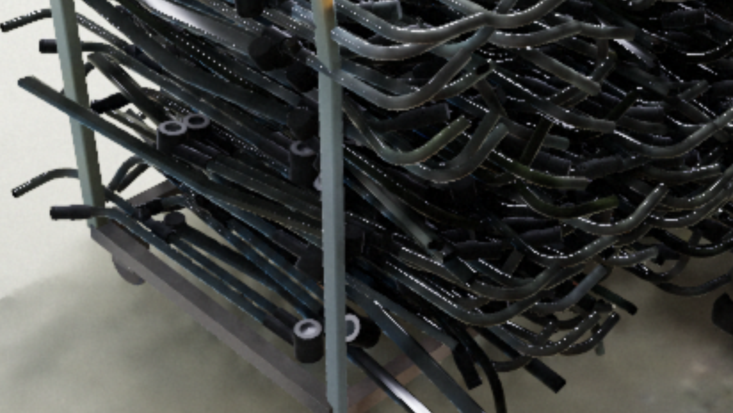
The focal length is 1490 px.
Query: Given the surface at (399, 388) and the surface at (292, 47), return the one closer to the camera.
Result: the surface at (292, 47)
Query: Tell me if the surface at (429, 2) is farther away than the surface at (161, 369).
Result: nope
Query: Can you tell how far the surface at (465, 193) is from the camera?
Result: 7.7 ft
Query: Which is closer: the surface at (102, 200), the surface at (13, 80)?
Result: the surface at (102, 200)
Query: Could you tell me how far apart the surface at (465, 193) and the surface at (292, 47) really are?
Result: 1.3 ft
